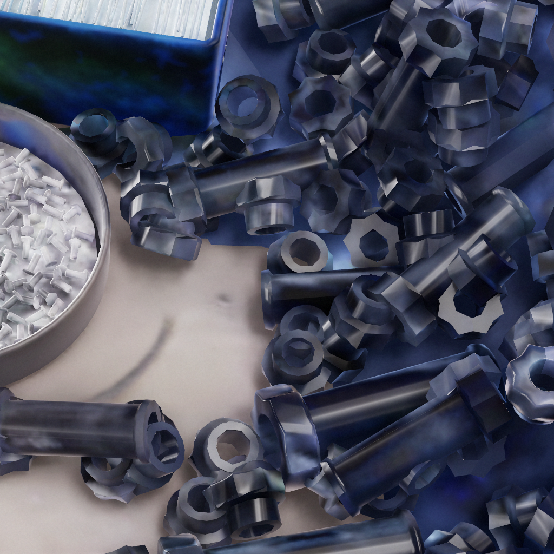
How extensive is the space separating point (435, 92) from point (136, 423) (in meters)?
0.113

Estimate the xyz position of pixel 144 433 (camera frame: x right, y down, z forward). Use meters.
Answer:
(-0.032, 0.038, 0.451)

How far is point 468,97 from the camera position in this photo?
46.9cm

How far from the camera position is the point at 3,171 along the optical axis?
517mm

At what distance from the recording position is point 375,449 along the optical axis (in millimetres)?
450

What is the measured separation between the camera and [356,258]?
0.499 m

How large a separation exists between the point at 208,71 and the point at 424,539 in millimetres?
138

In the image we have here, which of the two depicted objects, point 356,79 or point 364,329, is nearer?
point 364,329

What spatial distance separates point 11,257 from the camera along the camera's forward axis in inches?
19.57

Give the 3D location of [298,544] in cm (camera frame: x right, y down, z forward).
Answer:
(0.5, 6.4, 44.4)

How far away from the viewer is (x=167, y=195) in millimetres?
497

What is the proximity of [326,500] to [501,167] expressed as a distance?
0.328 ft

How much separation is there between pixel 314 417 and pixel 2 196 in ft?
0.376

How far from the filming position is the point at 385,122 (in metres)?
0.493

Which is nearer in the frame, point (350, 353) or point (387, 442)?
point (387, 442)

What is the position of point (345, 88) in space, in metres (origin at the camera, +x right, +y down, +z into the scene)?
(0.019, -0.051, 0.508)

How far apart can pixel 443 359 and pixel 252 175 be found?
2.83 inches

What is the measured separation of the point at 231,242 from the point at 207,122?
3.6 cm

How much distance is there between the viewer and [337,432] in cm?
46.1

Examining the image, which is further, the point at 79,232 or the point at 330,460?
the point at 79,232

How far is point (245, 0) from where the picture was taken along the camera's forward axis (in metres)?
0.529
